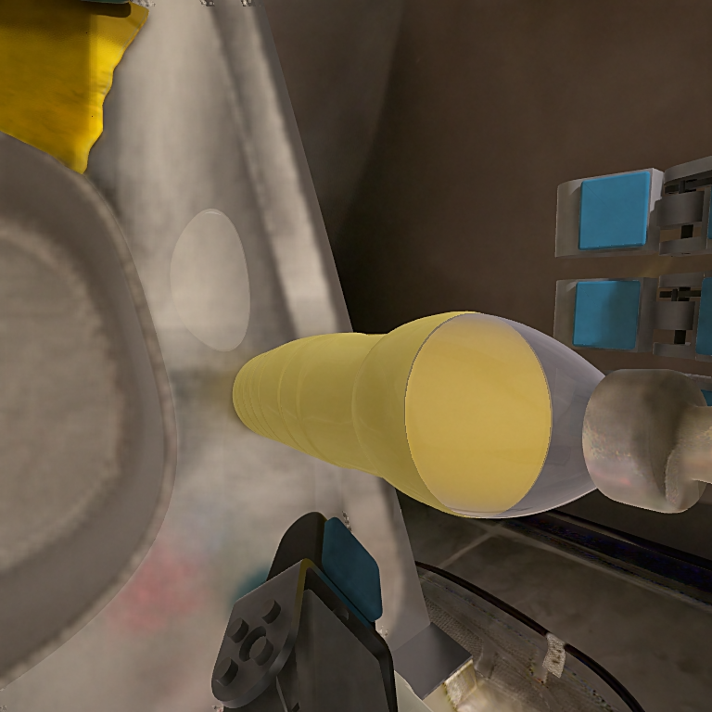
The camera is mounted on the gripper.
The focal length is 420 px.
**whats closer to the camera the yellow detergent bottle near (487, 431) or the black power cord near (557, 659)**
the yellow detergent bottle

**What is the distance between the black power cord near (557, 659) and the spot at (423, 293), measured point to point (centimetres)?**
27.3 centimetres

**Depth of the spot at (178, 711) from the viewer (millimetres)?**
245 millimetres

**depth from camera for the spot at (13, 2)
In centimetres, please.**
22.8 centimetres

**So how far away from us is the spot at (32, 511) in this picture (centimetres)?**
32.6 centimetres

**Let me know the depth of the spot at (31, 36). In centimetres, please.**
23.1 centimetres

